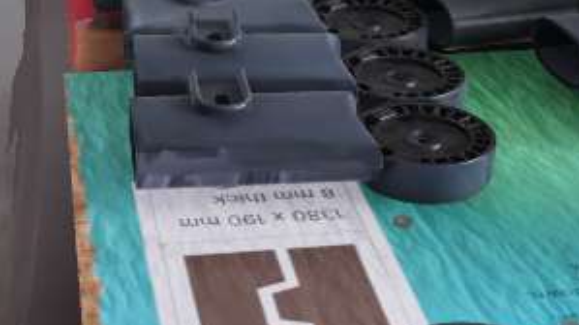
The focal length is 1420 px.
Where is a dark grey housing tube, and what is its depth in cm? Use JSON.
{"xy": [204, 151], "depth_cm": 59.4}
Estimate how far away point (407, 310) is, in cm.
54.2
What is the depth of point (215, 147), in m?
0.596
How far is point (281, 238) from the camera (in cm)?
58.7
